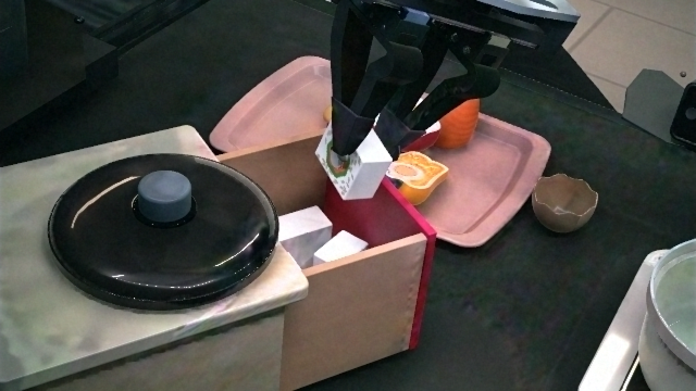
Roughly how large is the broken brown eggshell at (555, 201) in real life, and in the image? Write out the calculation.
True size ≈ 4.2 cm
Edge pixels: (531, 194), (593, 213)
Apparent size = √((593 − 531)² + (213 − 194)²) = 65 px
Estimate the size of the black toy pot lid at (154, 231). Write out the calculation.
True size ≈ 11.2 cm
Edge pixels: (47, 231), (279, 231)
Apparent size = 279 − 47 = 232 px
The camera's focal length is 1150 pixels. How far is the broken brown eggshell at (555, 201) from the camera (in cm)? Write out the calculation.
Depth = focal length × true size ÷ apparent size = 1150 × 4.2 ÷ 65 = 74.3 cm
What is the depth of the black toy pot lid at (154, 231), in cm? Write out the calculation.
Depth = focal length × true size ÷ apparent size = 1150 × 11.2 ÷ 232 = 55.5 cm
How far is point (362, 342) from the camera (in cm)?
64.2
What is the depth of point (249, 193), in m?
0.59
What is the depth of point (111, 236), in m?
0.55
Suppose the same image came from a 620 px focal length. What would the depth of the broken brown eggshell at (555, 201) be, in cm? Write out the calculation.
Depth = focal length × true size ÷ apparent size = 620 × 4.2 ÷ 65 = 40.1 cm
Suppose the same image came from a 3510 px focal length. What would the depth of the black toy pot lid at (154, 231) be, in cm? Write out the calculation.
Depth = focal length × true size ÷ apparent size = 3510 × 11.2 ÷ 232 = 169.4 cm
